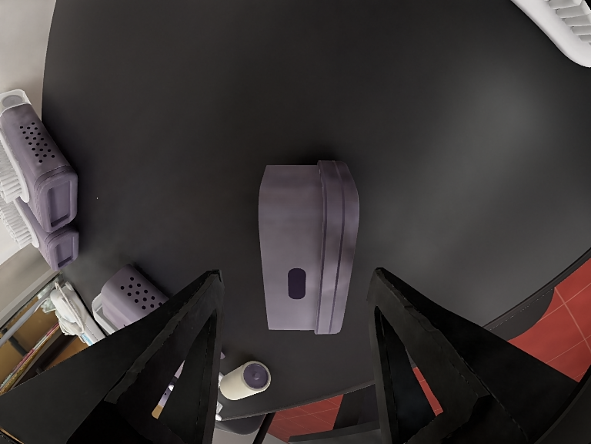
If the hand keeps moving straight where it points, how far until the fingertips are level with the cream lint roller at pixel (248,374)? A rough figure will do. 5 centimetres
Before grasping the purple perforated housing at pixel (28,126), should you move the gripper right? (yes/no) no
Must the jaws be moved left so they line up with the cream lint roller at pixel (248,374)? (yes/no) yes
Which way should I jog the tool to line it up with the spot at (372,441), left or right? right
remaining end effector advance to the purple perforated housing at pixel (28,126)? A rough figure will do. 12 centimetres
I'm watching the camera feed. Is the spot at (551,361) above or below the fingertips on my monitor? below
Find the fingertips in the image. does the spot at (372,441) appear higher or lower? lower
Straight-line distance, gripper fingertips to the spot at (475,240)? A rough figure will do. 9 centimetres
